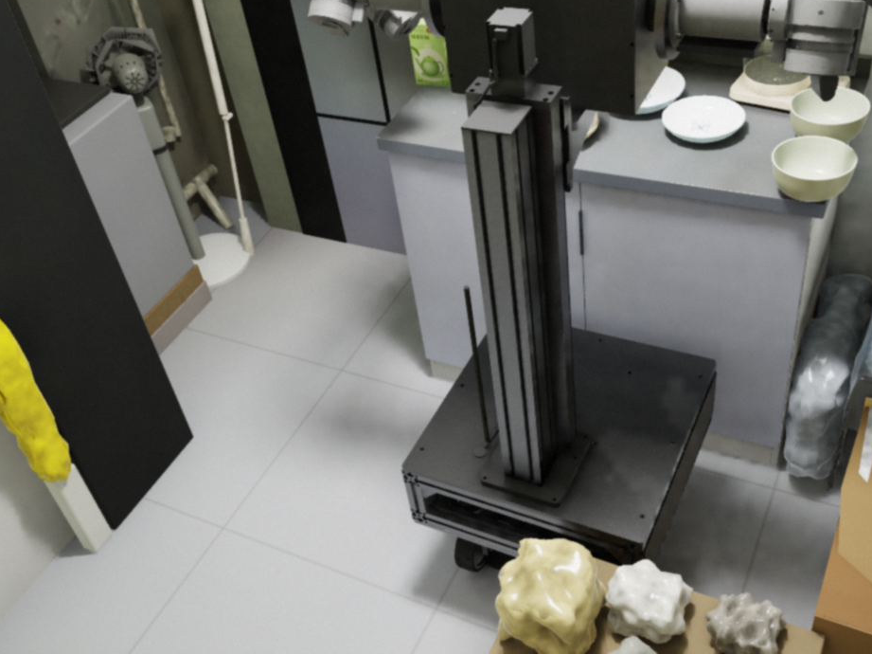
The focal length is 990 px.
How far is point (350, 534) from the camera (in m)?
2.441
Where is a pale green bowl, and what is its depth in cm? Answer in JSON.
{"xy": [808, 157], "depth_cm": 192.4}
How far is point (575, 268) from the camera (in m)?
2.273
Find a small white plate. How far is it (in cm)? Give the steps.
Position in the image: (703, 112)
Endpoints: (662, 119), (745, 119)
Span in the image = 745 - 662 = 83 px
Actual span ≈ 16.8 cm
Distance from the camera = focal length × actual span / span in the image = 990 × 16.8 / 83 = 200.4 cm
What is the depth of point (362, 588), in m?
2.319
